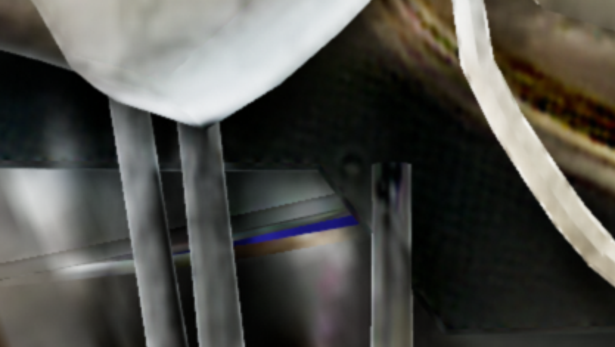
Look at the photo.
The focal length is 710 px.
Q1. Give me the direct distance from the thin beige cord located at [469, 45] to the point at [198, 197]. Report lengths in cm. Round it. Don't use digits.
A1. four centimetres

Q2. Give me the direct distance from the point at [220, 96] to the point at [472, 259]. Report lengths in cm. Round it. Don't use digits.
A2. three centimetres

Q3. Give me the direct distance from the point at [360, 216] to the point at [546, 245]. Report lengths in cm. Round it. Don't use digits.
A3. two centimetres

